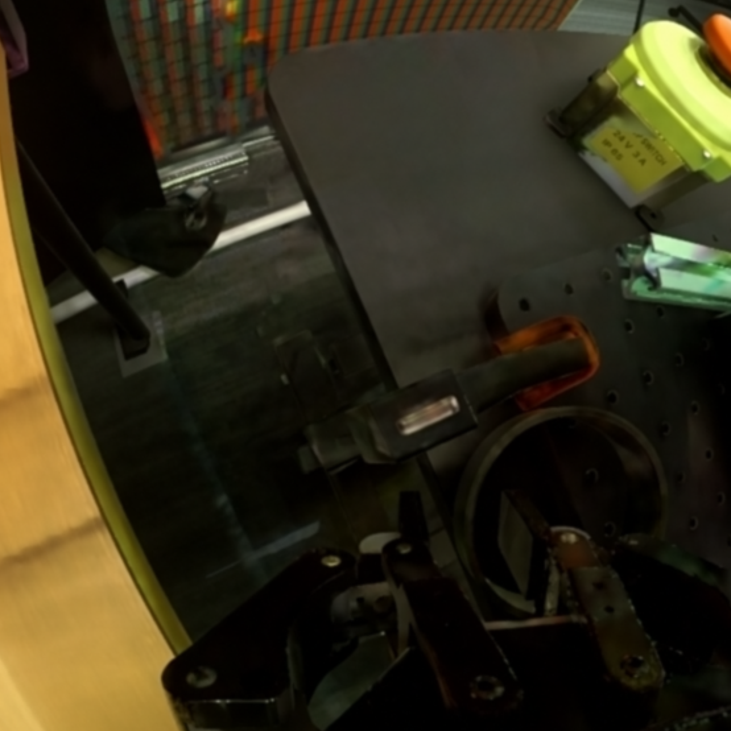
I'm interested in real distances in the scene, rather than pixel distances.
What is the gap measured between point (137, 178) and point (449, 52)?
82.9 centimetres

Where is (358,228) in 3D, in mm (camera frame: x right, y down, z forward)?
(-3, -55, 199)

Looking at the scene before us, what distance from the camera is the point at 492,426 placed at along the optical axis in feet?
0.642

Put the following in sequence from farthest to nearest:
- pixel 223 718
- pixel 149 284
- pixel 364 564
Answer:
pixel 149 284, pixel 364 564, pixel 223 718

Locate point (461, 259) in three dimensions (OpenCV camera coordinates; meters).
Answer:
(0.040, -0.045, 0.207)

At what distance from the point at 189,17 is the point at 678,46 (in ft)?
2.353

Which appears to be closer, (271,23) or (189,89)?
(271,23)

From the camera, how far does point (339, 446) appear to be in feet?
0.745

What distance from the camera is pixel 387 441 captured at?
0.141 metres

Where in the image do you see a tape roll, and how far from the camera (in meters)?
[643, 516], 0.170 meters

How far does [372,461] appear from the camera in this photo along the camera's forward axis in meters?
0.158

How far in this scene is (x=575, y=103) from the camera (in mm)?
220

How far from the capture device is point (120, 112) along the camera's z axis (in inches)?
26.41

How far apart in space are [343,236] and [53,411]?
127mm

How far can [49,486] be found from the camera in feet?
0.470

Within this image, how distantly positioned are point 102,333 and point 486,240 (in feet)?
3.170

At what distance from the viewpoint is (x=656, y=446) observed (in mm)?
198

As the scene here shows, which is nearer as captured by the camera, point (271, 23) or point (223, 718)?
point (223, 718)
